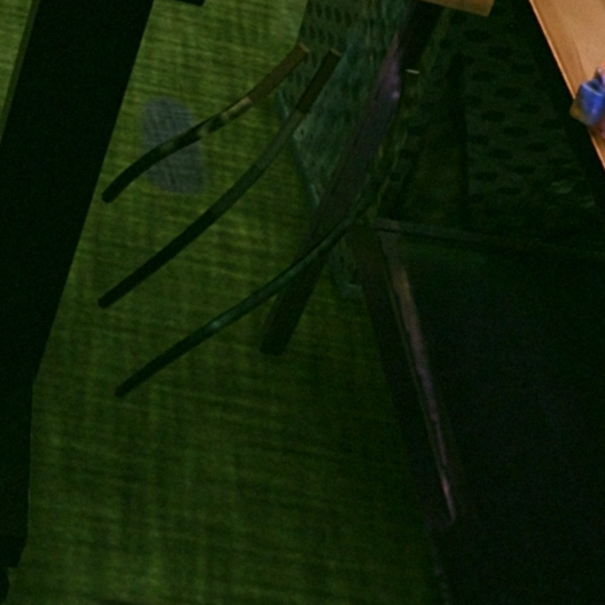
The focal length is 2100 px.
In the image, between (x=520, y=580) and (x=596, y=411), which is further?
(x=596, y=411)

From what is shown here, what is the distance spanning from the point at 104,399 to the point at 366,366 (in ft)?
0.833

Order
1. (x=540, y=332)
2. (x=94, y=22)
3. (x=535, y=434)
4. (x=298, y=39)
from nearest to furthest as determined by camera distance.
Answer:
1. (x=94, y=22)
2. (x=535, y=434)
3. (x=540, y=332)
4. (x=298, y=39)

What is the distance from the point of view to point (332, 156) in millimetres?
1957

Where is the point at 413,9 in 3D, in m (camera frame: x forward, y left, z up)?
(1.609, -0.085, 0.224)

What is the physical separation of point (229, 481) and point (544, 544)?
292mm

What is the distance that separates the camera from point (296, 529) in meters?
1.616

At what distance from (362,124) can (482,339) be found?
0.641 feet

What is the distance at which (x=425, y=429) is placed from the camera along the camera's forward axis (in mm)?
1524

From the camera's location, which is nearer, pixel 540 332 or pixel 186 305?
pixel 540 332

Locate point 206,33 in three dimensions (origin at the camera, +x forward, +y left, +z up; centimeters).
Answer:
(221.5, 10.1, 28.3)

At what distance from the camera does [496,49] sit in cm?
171.5

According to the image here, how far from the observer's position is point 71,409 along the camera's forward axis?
165.7cm

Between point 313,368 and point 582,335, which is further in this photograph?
point 313,368

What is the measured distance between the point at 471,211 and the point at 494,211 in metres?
0.021

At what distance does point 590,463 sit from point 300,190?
563mm

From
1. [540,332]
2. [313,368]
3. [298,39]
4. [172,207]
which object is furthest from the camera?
[298,39]

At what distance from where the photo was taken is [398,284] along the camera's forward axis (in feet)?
5.409

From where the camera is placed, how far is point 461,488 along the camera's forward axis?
1464 mm

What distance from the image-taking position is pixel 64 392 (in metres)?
1.671

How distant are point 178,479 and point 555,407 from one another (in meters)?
0.295

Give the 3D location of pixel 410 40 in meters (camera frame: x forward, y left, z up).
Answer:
(1.618, -0.083, 0.201)

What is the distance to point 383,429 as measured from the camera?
175.0cm
